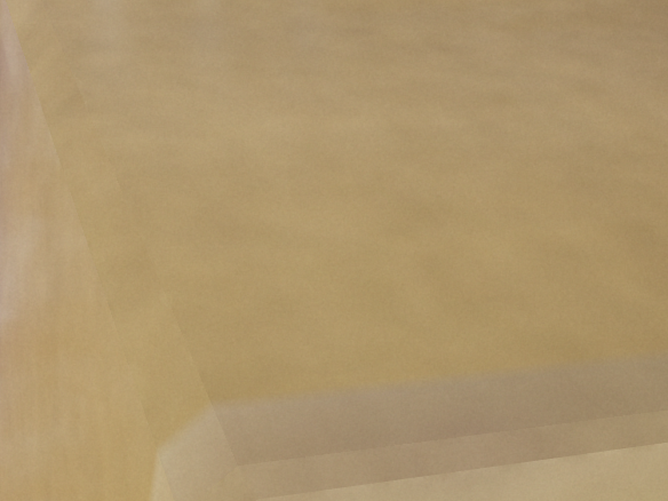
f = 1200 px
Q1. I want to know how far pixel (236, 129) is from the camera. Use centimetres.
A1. 14.5

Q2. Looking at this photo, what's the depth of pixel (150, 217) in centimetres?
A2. 12.3

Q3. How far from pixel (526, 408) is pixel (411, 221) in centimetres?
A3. 3.3

